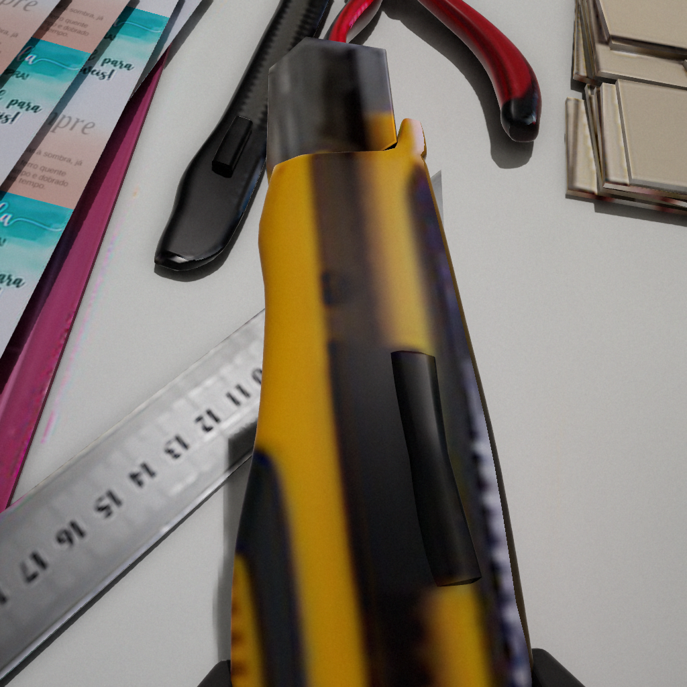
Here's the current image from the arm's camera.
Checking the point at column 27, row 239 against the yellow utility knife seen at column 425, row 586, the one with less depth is the yellow utility knife seen at column 425, row 586.
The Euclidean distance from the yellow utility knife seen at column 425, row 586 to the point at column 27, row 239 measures 14.6 cm.
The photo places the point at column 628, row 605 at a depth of 18.4 cm.
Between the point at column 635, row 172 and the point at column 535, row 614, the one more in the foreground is the point at column 535, row 614.
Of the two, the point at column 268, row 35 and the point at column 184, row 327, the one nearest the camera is the point at column 184, row 327.
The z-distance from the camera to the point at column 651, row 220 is 24.4 cm.
